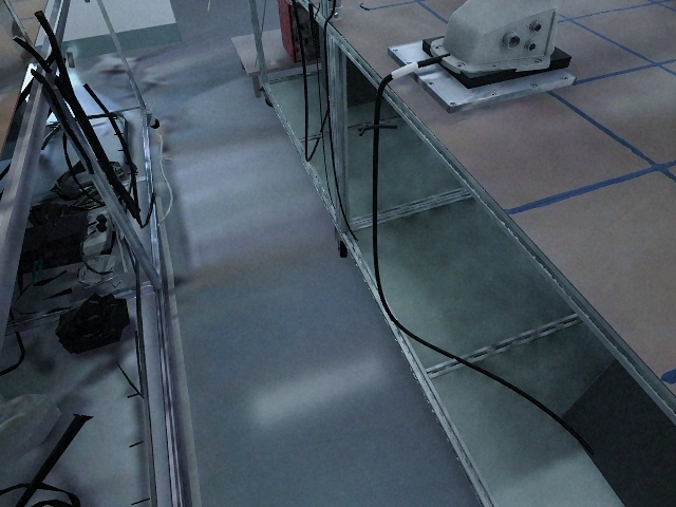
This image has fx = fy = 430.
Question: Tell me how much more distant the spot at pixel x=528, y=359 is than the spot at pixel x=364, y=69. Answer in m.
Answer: around 0.28 m

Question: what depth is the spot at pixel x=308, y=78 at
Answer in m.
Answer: around 2.31 m

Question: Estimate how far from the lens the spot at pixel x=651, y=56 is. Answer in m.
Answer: around 0.82 m

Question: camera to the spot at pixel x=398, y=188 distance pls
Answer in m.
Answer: around 1.68 m

